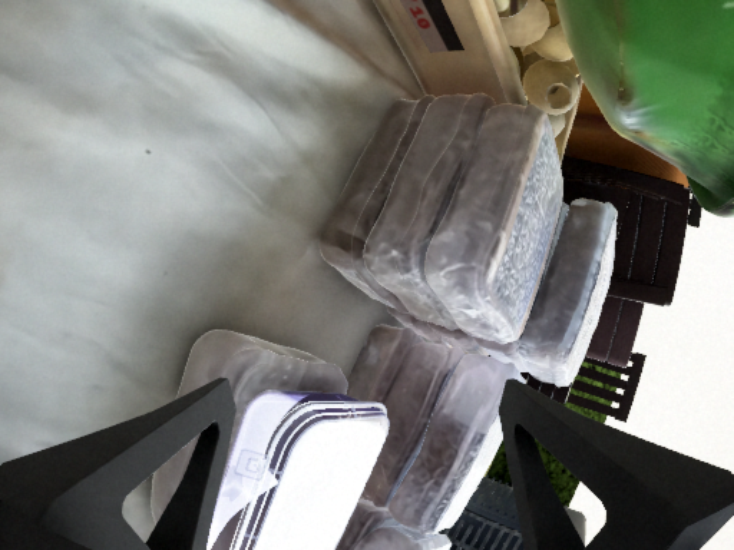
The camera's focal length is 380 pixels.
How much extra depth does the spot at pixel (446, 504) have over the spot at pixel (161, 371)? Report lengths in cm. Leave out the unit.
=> 4.7
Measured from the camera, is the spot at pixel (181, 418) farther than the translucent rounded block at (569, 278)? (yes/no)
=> no
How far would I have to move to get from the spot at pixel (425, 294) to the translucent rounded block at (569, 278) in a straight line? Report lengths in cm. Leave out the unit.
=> 11.9
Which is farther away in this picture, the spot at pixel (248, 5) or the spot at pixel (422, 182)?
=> spot at pixel (422, 182)
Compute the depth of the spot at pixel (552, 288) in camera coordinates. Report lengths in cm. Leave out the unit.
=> 25.0
